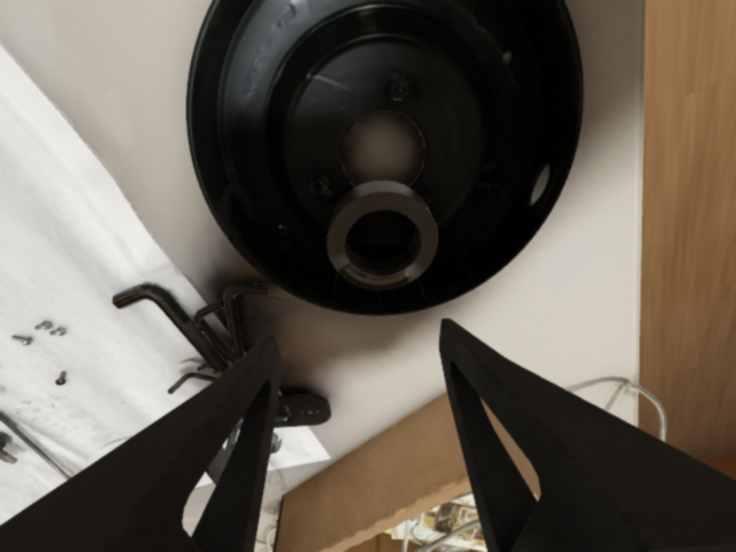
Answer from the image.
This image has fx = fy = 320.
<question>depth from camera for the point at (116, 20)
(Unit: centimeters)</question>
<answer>12 centimeters</answer>
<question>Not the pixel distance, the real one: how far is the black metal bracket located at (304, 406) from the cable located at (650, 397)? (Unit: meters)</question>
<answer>0.28 meters</answer>
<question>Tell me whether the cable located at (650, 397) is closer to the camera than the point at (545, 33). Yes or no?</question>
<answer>no</answer>
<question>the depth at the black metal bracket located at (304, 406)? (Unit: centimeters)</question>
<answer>24 centimeters</answer>
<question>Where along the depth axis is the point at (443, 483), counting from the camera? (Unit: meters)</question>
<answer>0.21 meters</answer>
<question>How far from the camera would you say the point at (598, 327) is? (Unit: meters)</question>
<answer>0.22 meters</answer>
